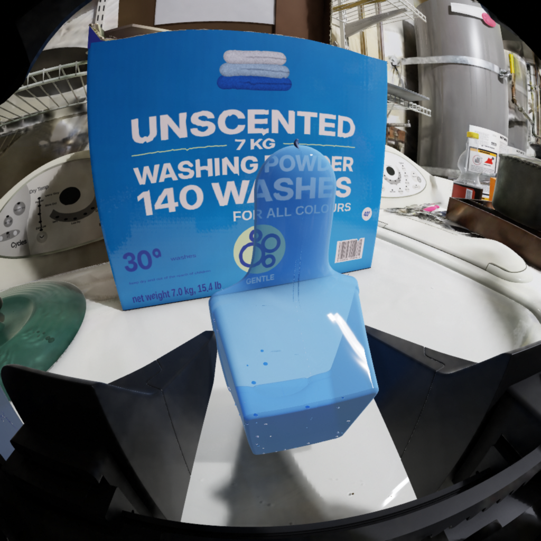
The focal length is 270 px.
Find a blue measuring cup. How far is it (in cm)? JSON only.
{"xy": [276, 365], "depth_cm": 8.0}
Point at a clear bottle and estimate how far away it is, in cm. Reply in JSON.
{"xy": [469, 159], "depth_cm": 55.7}
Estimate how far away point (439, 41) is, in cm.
70.0
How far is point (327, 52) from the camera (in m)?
0.183
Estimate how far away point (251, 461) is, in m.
0.114
